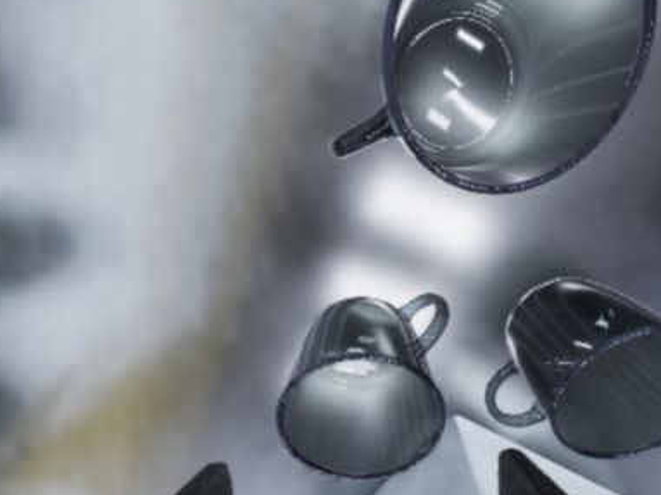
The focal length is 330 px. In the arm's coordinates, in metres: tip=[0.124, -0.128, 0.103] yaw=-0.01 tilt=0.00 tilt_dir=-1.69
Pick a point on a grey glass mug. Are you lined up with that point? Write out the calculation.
Grey glass mug: at (634, 368)
Where the gripper would land: (364, 346)
Gap right in the image ≈ 0.111 m
Gap up in the image ≈ -0.002 m
Image right, in the arm's axes = (cos(yaw), sin(yaw)) = (cos(-0.01), sin(-0.01)) = (1.000, -0.010)
Image up, in the arm's axes = (-sin(yaw), cos(yaw)) = (0.010, 1.000)
Move = gap right × image right + gap up × image up = 0.111 × (1.000, -0.010) + (-0.002) × (0.010, 1.000) = (0.111, -0.003) m
Goal = tip + move = (0.124, -0.128) + (0.111, -0.003) = (0.235, -0.131) m
Length of the move = √(0.111² + (-0.003)²) = 0.111 m
Lined up (within 0.02 m)? 0.111 ≥ 0.02, so no
